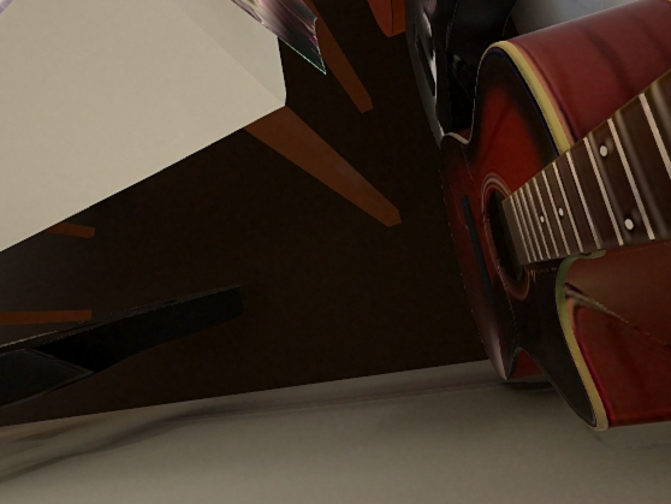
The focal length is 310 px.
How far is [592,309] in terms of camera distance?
21.6cm

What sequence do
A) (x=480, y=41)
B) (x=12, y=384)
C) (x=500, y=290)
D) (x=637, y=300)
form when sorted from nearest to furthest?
(x=637, y=300), (x=500, y=290), (x=480, y=41), (x=12, y=384)

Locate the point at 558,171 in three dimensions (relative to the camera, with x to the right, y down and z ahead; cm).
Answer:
(12.6, -4.6, 16.4)

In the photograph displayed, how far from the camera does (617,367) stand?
20.6 cm

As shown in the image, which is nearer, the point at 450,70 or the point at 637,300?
the point at 637,300

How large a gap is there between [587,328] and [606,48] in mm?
187

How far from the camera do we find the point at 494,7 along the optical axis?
1.204 feet

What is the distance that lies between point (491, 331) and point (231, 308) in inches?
22.95

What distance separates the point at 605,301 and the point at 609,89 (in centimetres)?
14.2

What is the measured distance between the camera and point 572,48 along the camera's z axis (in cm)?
18.4

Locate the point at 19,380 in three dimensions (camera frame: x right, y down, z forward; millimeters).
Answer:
(-443, 179, 484)

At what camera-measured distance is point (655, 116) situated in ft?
0.315

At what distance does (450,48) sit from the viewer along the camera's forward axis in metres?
0.436

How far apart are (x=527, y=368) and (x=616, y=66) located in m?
0.367

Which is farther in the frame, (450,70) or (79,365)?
(79,365)

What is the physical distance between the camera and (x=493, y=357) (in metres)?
0.511

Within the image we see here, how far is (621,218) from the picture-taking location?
125 millimetres

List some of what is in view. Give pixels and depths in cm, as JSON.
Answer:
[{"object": "acoustic guitar", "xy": [592, 235], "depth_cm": 14.8}]
